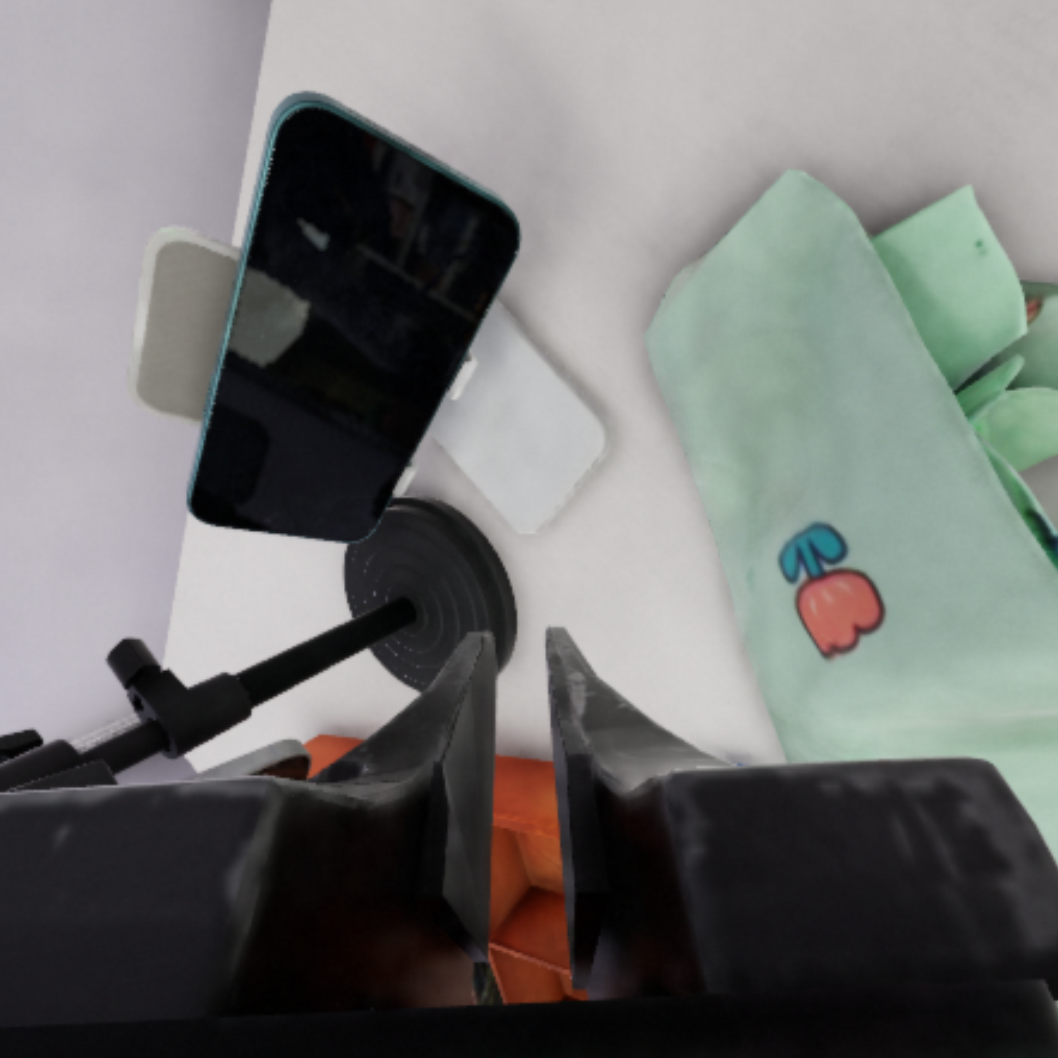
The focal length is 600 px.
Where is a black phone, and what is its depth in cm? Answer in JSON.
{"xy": [393, 264], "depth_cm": 17.5}
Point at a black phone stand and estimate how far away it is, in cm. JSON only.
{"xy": [432, 602], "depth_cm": 30.2}
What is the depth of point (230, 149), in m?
0.323
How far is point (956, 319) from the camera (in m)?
0.157
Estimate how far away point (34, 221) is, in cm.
28.4
